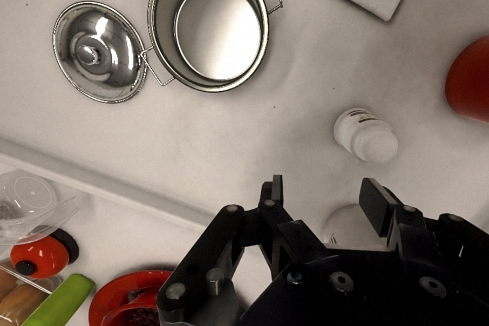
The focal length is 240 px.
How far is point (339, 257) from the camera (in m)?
0.078
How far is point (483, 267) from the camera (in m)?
0.094
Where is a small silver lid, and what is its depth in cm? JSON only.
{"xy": [79, 46], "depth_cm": 22.5}
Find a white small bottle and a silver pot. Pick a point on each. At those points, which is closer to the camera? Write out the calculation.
White small bottle: at (380, 142), depth ≈ 19.1 cm
Silver pot: at (226, 49), depth ≈ 23.1 cm
Comparison: 19.1 < 23.1
Closer: white small bottle
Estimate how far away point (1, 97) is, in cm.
25.9
